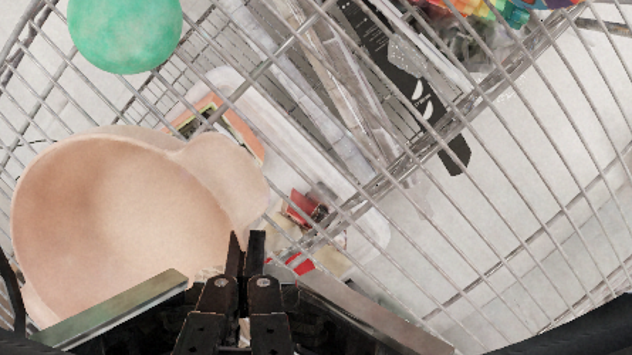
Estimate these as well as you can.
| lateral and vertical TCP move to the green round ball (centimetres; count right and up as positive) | (-6.2, 10.8) |
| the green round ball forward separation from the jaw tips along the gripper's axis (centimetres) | 3.4 |
